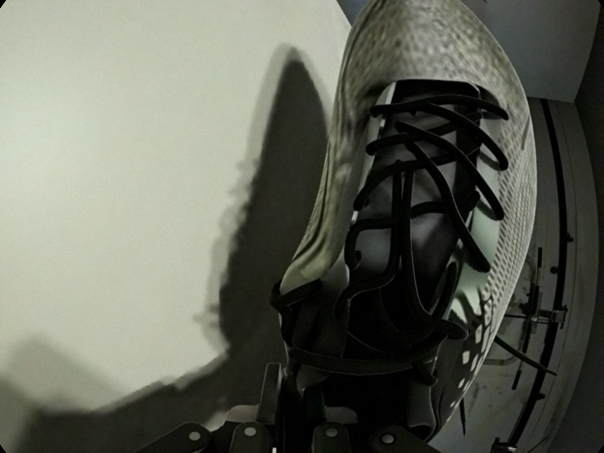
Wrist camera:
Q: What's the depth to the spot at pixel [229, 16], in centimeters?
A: The depth is 10.4 centimeters.
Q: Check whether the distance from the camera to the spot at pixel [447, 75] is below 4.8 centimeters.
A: no
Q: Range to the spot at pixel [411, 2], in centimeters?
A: Close to 7.1 centimeters.
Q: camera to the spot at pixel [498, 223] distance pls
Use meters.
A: 0.063 meters, roughly.
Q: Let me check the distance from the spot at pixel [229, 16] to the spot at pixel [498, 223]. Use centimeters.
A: Roughly 15.8 centimeters.
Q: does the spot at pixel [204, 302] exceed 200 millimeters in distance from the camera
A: no
